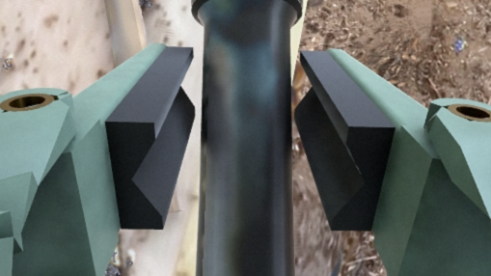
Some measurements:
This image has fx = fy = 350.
The wooden stick at pixel (120, 11) lies roughly 3.5in from the fingertips.
